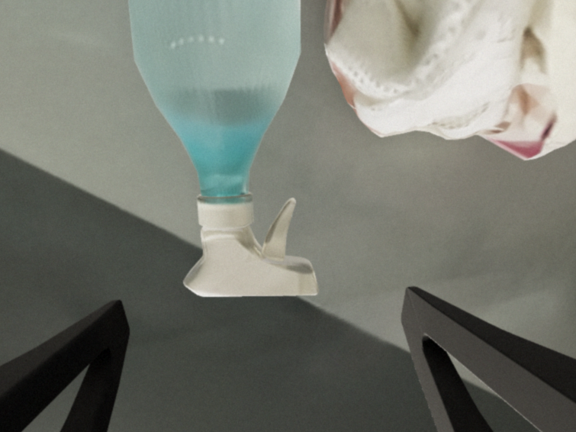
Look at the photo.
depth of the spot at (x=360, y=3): 27.5 centimeters
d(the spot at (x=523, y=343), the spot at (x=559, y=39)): 20.0 centimeters
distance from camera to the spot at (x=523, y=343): 7.8 centimeters
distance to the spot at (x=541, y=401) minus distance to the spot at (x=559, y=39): -14.2 centimeters
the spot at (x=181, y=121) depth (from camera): 19.3 centimeters
